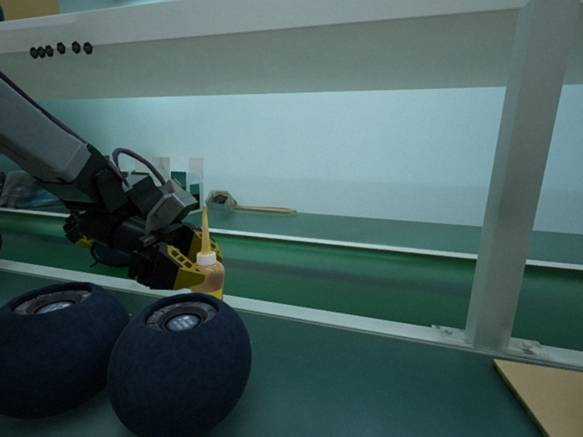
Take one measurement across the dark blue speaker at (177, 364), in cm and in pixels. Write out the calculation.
Physical span ≈ 12.0 cm
Edge pixels: (108, 364), (251, 364)
Span in the image = 251 − 108 = 143 px
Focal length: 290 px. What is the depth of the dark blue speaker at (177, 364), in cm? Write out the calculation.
Depth = focal length × physical span / span in the image = 290 × 12.0 / 143 = 24.3 cm
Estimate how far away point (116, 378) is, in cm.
23.3
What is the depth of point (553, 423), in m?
0.280
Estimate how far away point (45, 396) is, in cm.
25.1
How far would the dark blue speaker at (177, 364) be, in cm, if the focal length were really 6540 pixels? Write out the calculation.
Depth = focal length × physical span / span in the image = 6540 × 12.0 / 143 = 548.8 cm
